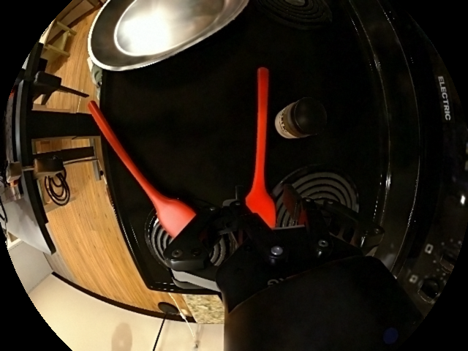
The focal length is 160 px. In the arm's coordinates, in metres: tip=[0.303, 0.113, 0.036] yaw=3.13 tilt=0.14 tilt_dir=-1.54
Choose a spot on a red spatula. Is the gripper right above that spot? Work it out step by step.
Red spatula: at (257, 193)
Where the gripper would land: (254, 178)
Offset right in the image ≈ 0.004 m
Offset up in the image ≈ -0.022 m
Image right, in the arm's axes = (cos(yaw), sin(yaw)) = (cos(3.13), sin(3.13)) = (-1.000, 0.012)
Image up, in the arm's axes = (-sin(yaw), cos(yaw)) = (-0.012, -1.000)
Move = offset right × image right + offset up × image up = 0.004 × (-1.000, 0.012) + (-0.022) × (-0.012, -1.000) = (-0.004, 0.022) m
Target = tip + move = (0.303, 0.113) + (-0.004, 0.022) = (0.299, 0.135) m
Length of the move = √((-0.004)² + 0.022²) = 0.022 m
Lined up (within 0.02 m)? 0.022 ≥ 0.02, so no
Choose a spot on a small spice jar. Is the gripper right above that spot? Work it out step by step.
Small spice jar: at (281, 118)
Where the gripper would land: (254, 178)
Offset right in the image ≈ 0.029 m
Offset up in the image ≈ 0.082 m
Image right, in the arm's axes = (cos(yaw), sin(yaw)) = (cos(3.13), sin(3.13)) = (-1.000, 0.012)
Image up, in the arm's axes = (-sin(yaw), cos(yaw)) = (-0.012, -1.000)
Move = offset right × image right + offset up × image up = 0.029 × (-1.000, 0.012) + 0.082 × (-0.012, -1.000) = (-0.030, -0.082) m
Target = tip + move = (0.303, 0.113) + (-0.030, -0.082) = (0.273, 0.031) m
Length of the move = √((-0.030)² + (-0.082)²) = 0.087 m
Lined up (within 0.02 m)? 0.087 ≥ 0.02, so no
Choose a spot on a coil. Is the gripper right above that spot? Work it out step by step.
Coil: at (353, 208)
Where the gripper would land: (254, 178)
Offset right in the image ≈ 0.196 m
Offset up in the image ≈ -0.059 m
Image right, in the arm's axes = (cos(yaw), sin(yaw)) = (cos(3.13), sin(3.13)) = (-1.000, 0.012)
Image up, in the arm's axes = (-sin(yaw), cos(yaw)) = (-0.012, -1.000)
Move = offset right × image right + offset up × image up = 0.196 × (-1.000, 0.012) + (-0.059) × (-0.012, -1.000) = (-0.195, 0.061) m
Target = tip + move = (0.303, 0.113) + (-0.195, 0.061) = (0.108, 0.174) m
Length of the move = √((-0.195)² + 0.061²) = 0.204 m
Lined up (within 0.02 m)? 0.204 ≥ 0.02, so no
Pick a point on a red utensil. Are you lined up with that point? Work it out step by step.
Red utensil: at (173, 219)
Where the gripper would land: (254, 178)
Offset right in the image ≈ -0.124 m
Offset up in the image ≈ -0.061 m
Image right, in the arm's axes = (cos(yaw), sin(yaw)) = (cos(3.13), sin(3.13)) = (-1.000, 0.012)
Image up, in the arm's axes = (-sin(yaw), cos(yaw)) = (-0.012, -1.000)
Move = offset right × image right + offset up × image up = -0.124 × (-1.000, 0.012) + (-0.061) × (-0.012, -1.000) = (0.125, 0.060) m
Target = tip + move = (0.303, 0.113) + (0.125, 0.060) = (0.428, 0.173) m
Length of the move = √(0.125² + 0.060²) = 0.139 m
Lined up (within 0.02 m)? 0.139 ≥ 0.02, so no
